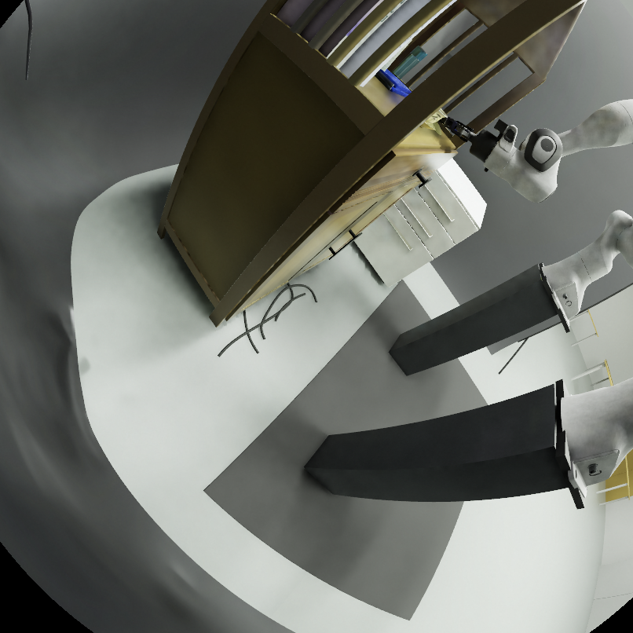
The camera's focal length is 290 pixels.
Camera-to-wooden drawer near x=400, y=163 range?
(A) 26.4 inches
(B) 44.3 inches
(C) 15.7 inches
(C) 15.7 inches
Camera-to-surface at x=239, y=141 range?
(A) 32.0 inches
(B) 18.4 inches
(B) 18.4 inches
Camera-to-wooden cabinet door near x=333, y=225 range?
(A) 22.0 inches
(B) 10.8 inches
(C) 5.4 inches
(A) 22.0 inches
